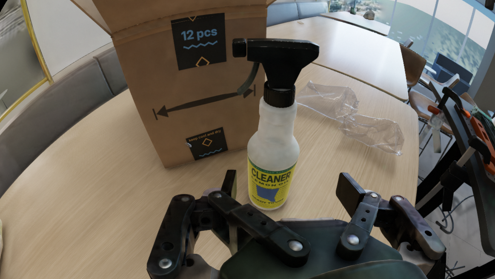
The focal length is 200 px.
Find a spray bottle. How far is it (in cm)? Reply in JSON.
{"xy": [275, 163], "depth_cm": 22.6}
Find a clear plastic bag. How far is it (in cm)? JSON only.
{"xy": [317, 99], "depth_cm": 43.5}
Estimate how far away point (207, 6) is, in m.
0.189
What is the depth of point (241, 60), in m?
0.270
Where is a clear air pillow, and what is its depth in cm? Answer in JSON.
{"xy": [384, 140], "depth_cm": 34.0}
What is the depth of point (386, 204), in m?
0.111
